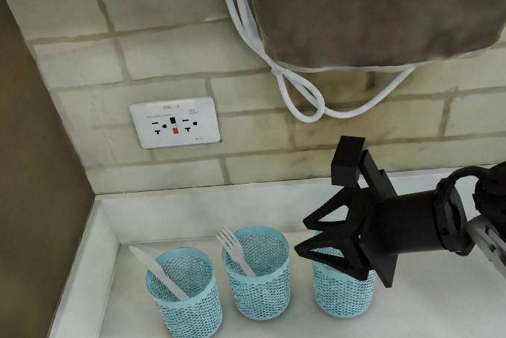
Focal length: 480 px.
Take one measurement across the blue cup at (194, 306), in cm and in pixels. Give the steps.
Real size: about 13.6 cm
Endpoints: (167, 251), (210, 336)
Size in pixels = sqrt((210 - 167)^2 + (336 - 251)^2) = 95 px
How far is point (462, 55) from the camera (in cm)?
45.4
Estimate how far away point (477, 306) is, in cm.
66.7
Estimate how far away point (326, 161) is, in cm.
71.7
